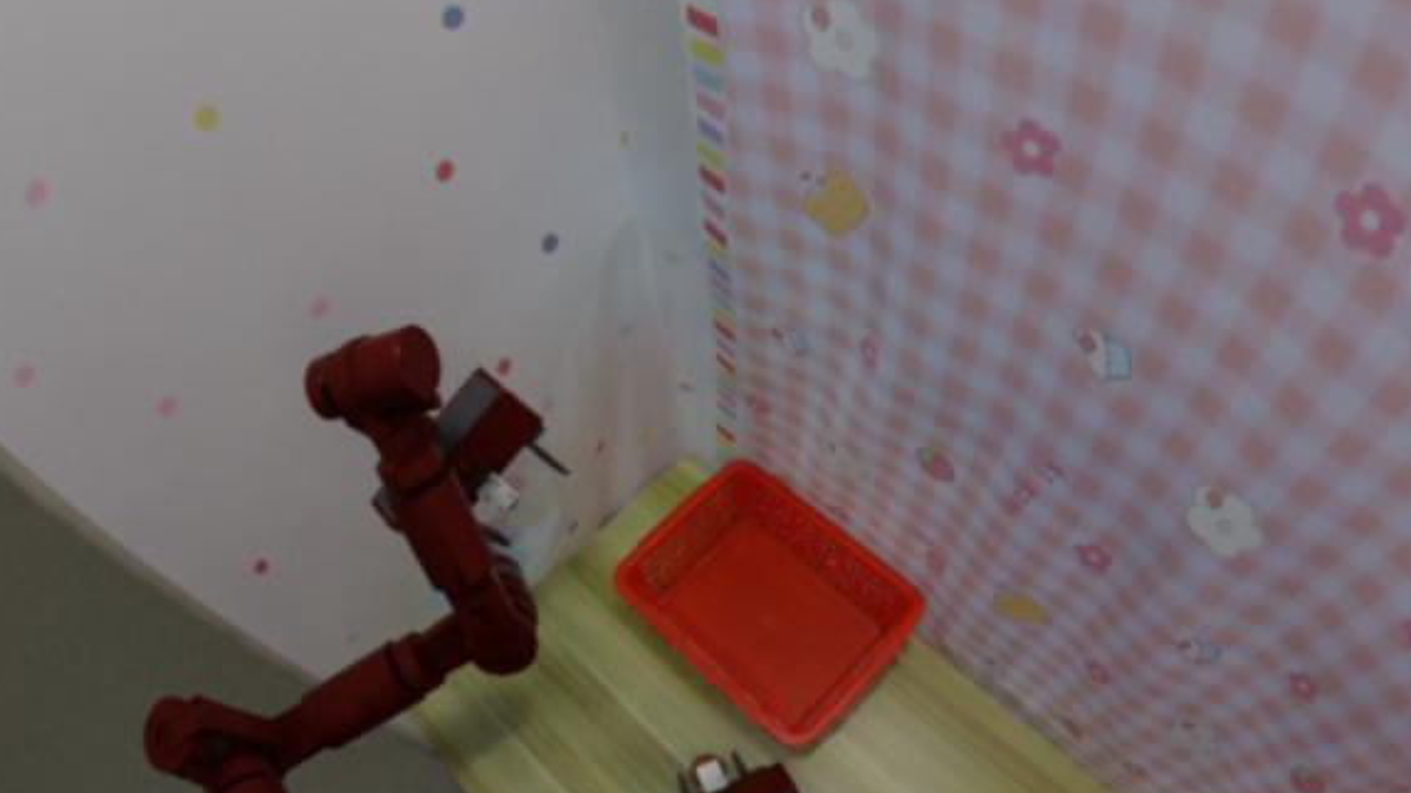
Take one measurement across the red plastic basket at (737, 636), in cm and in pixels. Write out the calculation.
Actual size ~ 27.3 cm
Edge pixels: (699, 674), (833, 523)
Size in the image = sqrt((833 - 699)**2 + (674 - 523)**2) = 202 px
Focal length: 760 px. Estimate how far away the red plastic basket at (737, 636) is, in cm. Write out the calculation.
Depth = focal length * actual size / size in the image = 760 * 27.3 / 202 = 102.7 cm
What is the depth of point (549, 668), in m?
1.06
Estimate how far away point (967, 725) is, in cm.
95.0
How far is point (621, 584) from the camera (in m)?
1.01
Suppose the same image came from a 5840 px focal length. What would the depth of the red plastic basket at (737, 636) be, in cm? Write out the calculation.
Depth = focal length * actual size / size in the image = 5840 * 27.3 / 202 = 789.3 cm
